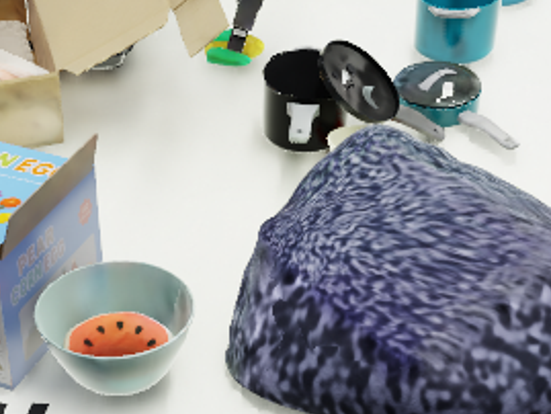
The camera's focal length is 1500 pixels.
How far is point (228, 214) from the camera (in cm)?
179.4
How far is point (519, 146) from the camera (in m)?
1.877
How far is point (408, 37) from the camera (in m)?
2.094
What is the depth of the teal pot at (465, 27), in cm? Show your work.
Real size ≈ 11.0 cm
Edge pixels: (416, 12), (499, 19)
Size in the image = √((499 − 416)² + (19 − 12)²) = 83 px
Distance from the camera = focal length × real size ÷ size in the image = 1500 × 11.0 ÷ 83 = 198.8 cm
